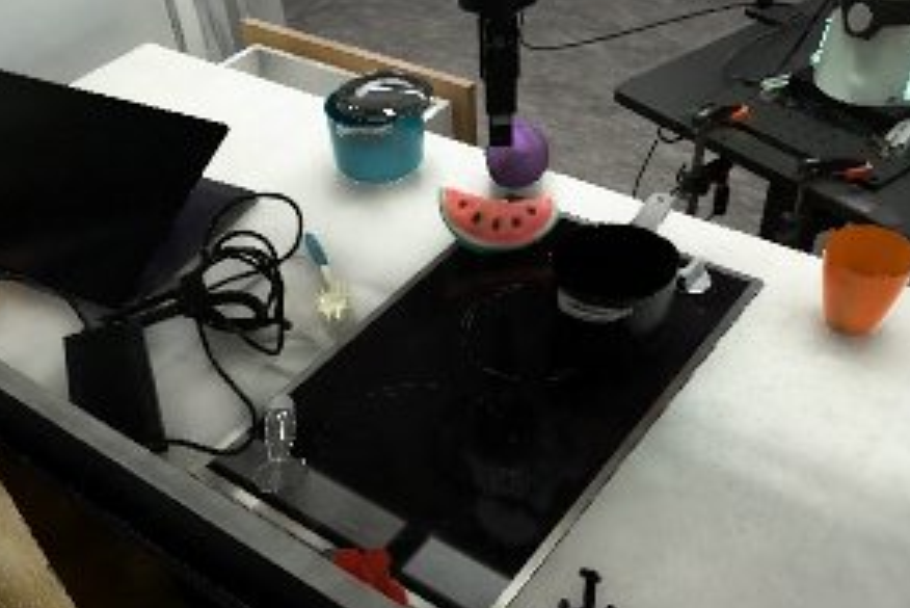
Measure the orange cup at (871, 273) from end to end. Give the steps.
True span ~ 9.9 cm
Edges: (871, 224), (871, 333)
Span in pixels = 333 - 224 = 109 px
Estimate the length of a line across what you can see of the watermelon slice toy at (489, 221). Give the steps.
True span ~ 11.1 cm
Edges: (442, 217), (551, 227)
Span in pixels = sqrt((551 - 442)**2 + (227 - 217)**2) = 109 px
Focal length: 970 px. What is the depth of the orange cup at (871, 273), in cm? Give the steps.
Distance from the camera = focal length * true span / span in pixels = 970 * 9.9 / 109 = 88.1 cm
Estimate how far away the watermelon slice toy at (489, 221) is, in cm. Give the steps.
Distance from the camera = focal length * true span / span in pixels = 970 * 11.1 / 109 = 98.8 cm
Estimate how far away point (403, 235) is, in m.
1.053
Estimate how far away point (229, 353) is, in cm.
93.5
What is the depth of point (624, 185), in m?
2.660
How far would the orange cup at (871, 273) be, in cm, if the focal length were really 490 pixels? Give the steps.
Distance from the camera = focal length * true span / span in pixels = 490 * 9.9 / 109 = 44.5 cm
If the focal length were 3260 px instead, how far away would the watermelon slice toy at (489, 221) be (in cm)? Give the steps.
Distance from the camera = focal length * true span / span in pixels = 3260 * 11.1 / 109 = 332.0 cm
